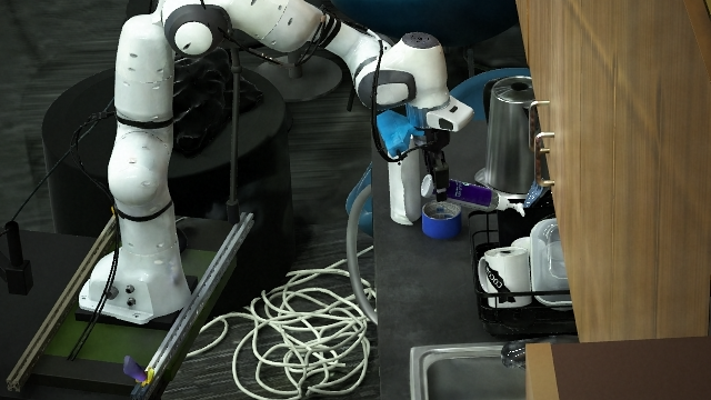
Compute the depth of the purple bottle at (464, 197) in camera coordinates. [m] A rough figure will do. Format: JSON
Answer: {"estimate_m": 4.4}
Compute the depth of the surface at (48, 125) in camera coordinates. [m] A rough figure will do. Format: JSON
Answer: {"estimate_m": 6.0}
Compute the depth of the surface at (580, 236) in camera coordinates. [m] A rough figure will do. Format: JSON
Answer: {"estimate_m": 3.4}
Compute the depth of the surface at (639, 273) in camera coordinates. [m] A rough figure will do. Format: JSON
Answer: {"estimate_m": 2.7}
Compute the depth of the surface at (142, 301) in camera coordinates. [m] A rough figure will do. Format: JSON
Answer: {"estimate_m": 4.4}
Compute the depth of the surface at (128, 258) in camera coordinates. [m] A rough figure will do. Format: JSON
Answer: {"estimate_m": 4.4}
Is the surface at (399, 242) further away from the camera than the surface at (187, 361)? Format: JSON
Answer: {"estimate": false}
